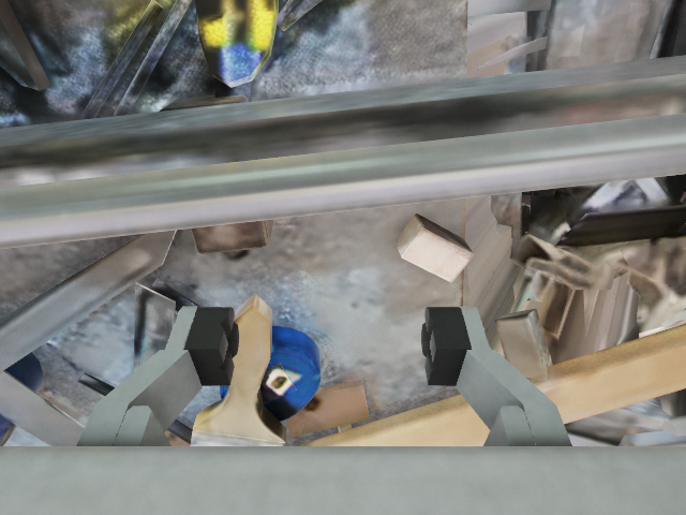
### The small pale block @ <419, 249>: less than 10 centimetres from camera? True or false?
false

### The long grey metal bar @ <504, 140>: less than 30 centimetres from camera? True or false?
true

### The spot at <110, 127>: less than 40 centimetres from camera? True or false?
true

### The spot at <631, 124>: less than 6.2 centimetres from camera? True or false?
false

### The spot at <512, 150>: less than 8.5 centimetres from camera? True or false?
false

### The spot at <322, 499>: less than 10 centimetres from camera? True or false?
true

